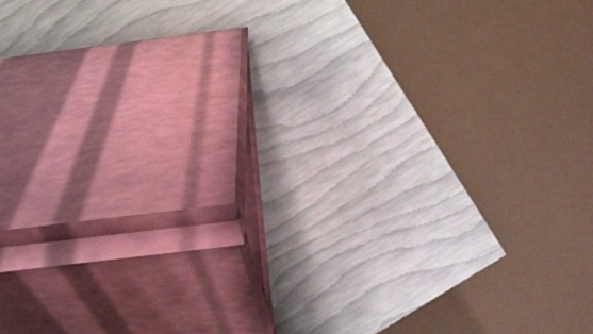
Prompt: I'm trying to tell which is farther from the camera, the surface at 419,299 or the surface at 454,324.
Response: the surface at 454,324

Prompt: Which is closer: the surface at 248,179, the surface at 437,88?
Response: the surface at 248,179

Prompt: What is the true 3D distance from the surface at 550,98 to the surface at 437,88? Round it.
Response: around 4 cm

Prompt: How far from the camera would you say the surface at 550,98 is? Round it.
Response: around 23 cm

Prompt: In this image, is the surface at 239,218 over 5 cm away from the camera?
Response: yes

